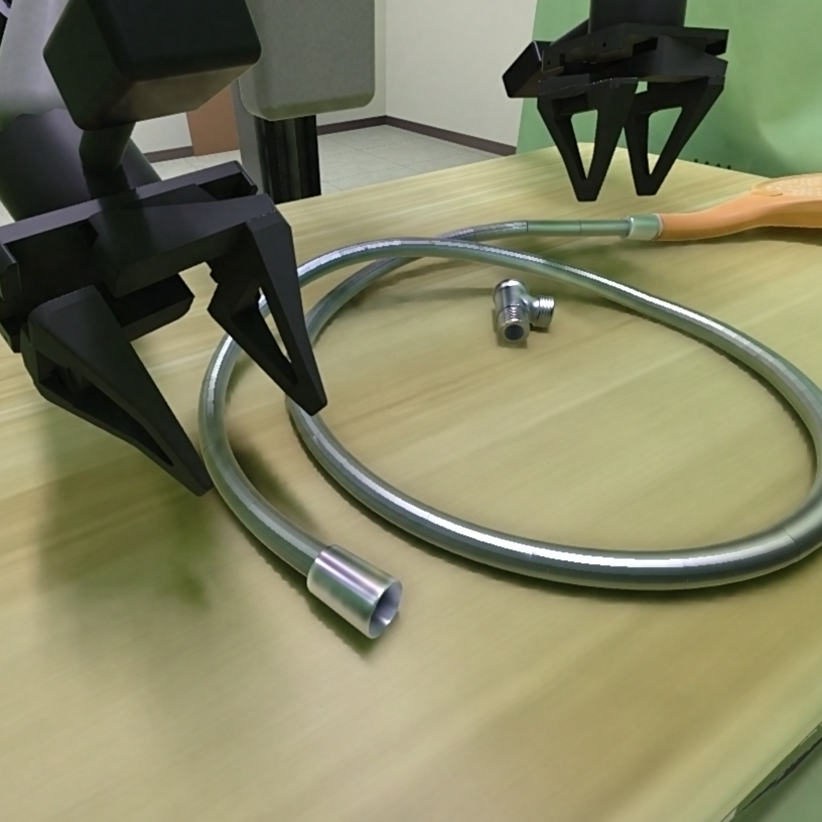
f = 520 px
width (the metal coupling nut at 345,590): 0.8 in
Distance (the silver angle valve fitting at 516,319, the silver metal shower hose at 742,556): 7.3 in
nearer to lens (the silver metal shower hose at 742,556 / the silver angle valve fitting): the silver metal shower hose
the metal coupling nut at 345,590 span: 1.5 in
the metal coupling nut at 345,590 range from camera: 7.6 in
